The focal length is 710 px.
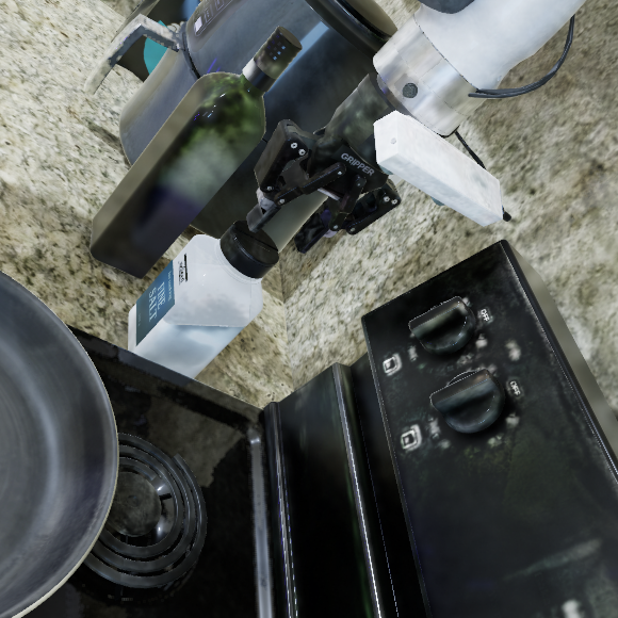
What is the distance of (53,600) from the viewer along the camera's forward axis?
455 mm

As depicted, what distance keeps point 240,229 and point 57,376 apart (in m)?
0.22

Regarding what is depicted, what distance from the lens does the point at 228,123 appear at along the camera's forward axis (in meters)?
0.67

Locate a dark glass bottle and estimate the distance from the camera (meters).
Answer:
(222, 116), 0.665 meters

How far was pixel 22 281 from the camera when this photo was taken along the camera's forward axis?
2.223 ft

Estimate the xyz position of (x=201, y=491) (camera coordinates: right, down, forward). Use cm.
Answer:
(-8.8, 15.0, 59.3)

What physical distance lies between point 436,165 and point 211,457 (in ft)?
1.03

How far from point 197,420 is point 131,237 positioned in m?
0.22

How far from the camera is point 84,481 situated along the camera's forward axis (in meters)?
0.48

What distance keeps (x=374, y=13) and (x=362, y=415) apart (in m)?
0.51

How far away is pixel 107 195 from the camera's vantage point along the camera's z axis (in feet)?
2.80

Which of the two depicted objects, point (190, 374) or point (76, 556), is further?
point (190, 374)

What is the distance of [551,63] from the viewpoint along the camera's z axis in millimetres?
736

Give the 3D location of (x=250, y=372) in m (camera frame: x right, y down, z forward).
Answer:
(-0.067, 0.073, 0.823)

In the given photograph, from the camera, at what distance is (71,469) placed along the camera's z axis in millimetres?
489

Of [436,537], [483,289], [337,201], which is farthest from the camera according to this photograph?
[337,201]

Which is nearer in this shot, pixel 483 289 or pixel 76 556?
pixel 76 556

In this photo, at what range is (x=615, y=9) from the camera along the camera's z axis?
69.2cm
